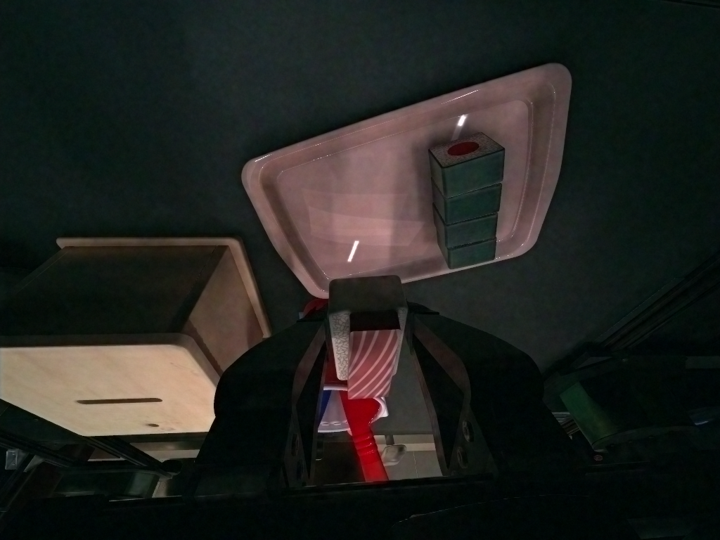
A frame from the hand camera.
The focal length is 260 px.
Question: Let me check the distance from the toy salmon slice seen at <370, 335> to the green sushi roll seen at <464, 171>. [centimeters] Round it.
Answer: approx. 11 cm

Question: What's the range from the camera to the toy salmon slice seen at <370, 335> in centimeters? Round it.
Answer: approx. 12 cm

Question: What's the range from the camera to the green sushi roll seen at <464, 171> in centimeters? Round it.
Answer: approx. 16 cm

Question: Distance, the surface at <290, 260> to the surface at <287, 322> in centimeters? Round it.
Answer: approx. 11 cm

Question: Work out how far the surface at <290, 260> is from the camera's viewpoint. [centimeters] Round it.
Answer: approx. 24 cm

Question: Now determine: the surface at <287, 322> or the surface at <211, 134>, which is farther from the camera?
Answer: the surface at <287, 322>

